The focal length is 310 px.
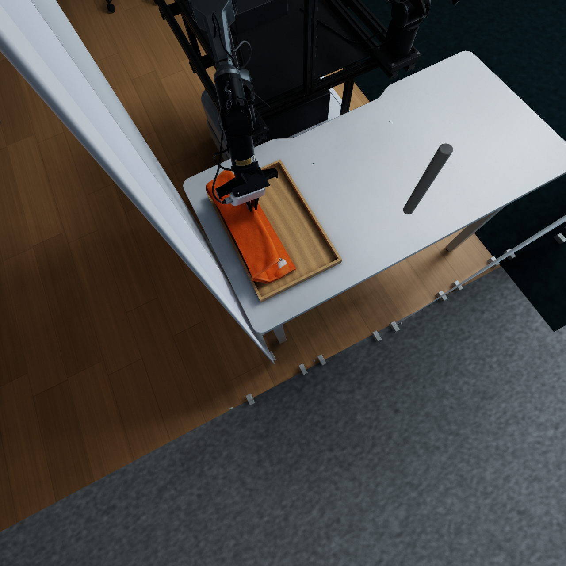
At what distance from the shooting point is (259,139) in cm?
107.7

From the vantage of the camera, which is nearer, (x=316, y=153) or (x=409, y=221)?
(x=409, y=221)

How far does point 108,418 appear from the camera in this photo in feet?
5.09

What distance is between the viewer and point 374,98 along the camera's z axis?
6.839ft

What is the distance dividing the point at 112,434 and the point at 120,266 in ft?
2.92

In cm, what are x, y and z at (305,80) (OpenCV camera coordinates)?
(7.9, -71.7, 110.5)

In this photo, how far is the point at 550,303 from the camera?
160.9 cm

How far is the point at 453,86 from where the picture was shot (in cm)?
113.2

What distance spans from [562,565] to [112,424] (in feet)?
6.75

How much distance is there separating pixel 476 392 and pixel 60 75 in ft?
5.93

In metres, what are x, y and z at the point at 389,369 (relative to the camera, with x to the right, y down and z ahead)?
(0.529, 0.428, 1.551)

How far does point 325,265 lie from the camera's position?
91.8 centimetres

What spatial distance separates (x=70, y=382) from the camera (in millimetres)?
1617

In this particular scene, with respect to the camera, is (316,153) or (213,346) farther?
(213,346)

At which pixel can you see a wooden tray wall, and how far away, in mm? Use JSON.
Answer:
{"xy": [264, 298], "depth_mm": 897}

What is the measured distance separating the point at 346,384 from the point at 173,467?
90.6 cm

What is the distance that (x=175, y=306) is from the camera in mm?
1714

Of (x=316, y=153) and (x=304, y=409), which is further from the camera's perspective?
(x=304, y=409)
